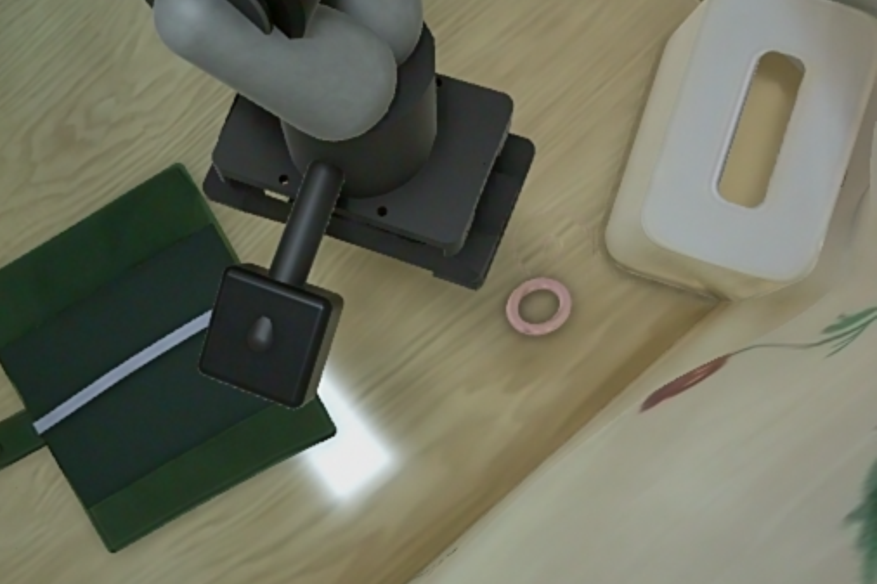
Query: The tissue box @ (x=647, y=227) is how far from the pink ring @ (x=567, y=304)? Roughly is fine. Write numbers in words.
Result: four inches
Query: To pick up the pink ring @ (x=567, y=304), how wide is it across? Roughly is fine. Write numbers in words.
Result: two inches
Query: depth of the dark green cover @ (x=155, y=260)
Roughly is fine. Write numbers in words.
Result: twenty-seven inches
